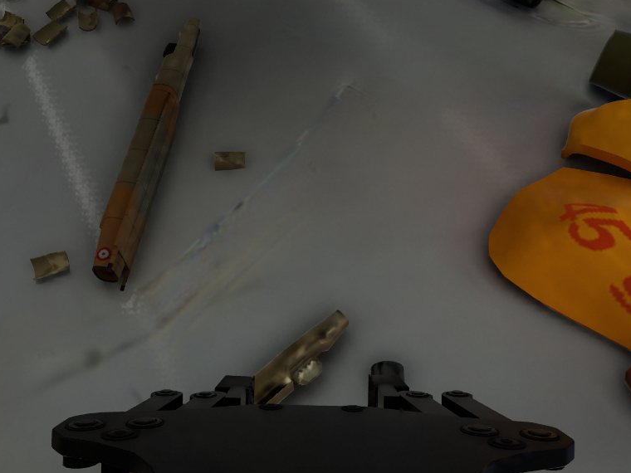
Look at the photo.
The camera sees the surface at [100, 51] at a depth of 344 millimetres.
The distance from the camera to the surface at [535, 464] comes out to 97 millimetres.
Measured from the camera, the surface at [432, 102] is 325 millimetres away.
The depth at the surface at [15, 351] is 248 millimetres.
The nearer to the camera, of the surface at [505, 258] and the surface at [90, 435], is the surface at [90, 435].
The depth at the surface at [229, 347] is 249 millimetres.
